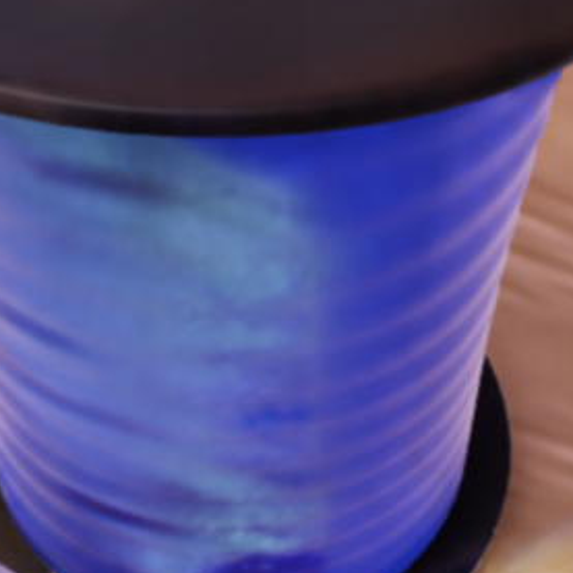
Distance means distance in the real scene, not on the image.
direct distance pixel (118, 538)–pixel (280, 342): 0.045 m
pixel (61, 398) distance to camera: 0.116 m
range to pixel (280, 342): 0.103 m
